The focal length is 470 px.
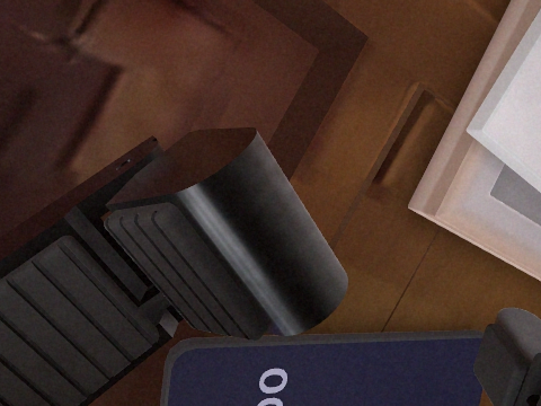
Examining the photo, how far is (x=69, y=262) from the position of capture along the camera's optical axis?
65 mm

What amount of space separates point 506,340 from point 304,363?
3.39 inches

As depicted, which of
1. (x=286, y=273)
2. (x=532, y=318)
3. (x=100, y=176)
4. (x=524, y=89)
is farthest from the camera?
(x=524, y=89)

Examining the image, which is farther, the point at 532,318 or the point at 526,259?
the point at 526,259

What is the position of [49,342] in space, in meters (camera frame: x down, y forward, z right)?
(0.019, 0.066, -0.030)

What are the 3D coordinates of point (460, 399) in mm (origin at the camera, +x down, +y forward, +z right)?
(94, 221, 91)

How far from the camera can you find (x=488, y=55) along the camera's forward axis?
0.634ft

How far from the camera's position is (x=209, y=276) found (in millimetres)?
54

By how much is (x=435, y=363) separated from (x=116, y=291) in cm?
18.4

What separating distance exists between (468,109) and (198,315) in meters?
0.165

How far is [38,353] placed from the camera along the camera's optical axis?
0.217ft

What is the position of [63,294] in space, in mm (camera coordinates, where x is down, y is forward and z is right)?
(12, 66, -28)

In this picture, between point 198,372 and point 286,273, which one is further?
point 198,372

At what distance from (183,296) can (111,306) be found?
0.042 feet

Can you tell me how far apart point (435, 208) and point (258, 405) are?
10.4cm

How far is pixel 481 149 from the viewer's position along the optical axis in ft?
0.589

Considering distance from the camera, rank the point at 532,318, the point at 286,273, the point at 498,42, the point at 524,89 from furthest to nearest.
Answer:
the point at 498,42
the point at 524,89
the point at 532,318
the point at 286,273

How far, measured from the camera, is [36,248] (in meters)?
0.065

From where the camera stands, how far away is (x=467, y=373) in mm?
219

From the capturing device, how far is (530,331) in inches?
5.09

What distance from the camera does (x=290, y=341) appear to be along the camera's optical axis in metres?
0.188

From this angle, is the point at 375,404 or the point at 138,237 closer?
the point at 138,237
